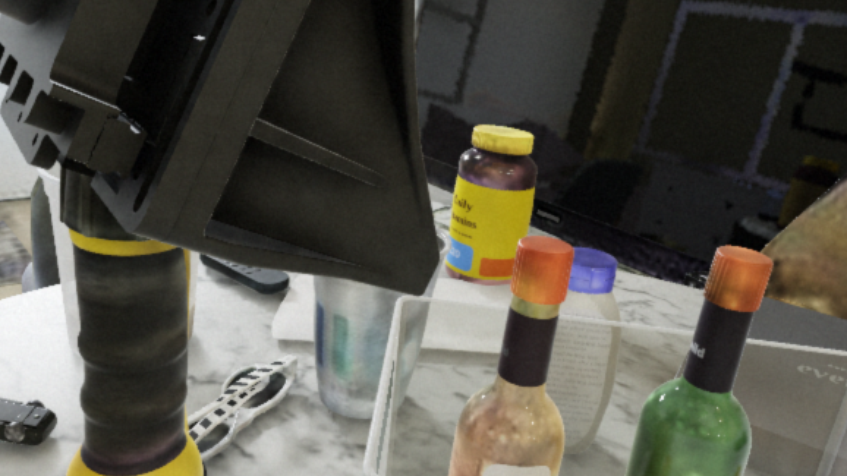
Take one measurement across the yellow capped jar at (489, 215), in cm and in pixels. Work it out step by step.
Real span ~ 13.6 cm
Opposite edges: (480, 285), (499, 152)
Span in the image = sqrt((499 - 480)**2 + (285 - 152)**2) = 134 px
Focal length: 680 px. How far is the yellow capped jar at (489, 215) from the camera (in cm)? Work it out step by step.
Distance from the camera = focal length * real span / span in the image = 680 * 13.6 / 134 = 69.0 cm
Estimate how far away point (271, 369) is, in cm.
46.9
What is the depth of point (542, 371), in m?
0.291
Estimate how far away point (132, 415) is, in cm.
28.9
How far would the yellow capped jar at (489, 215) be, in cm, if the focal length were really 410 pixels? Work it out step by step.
Distance from the camera = focal length * real span / span in the image = 410 * 13.6 / 134 = 41.6 cm
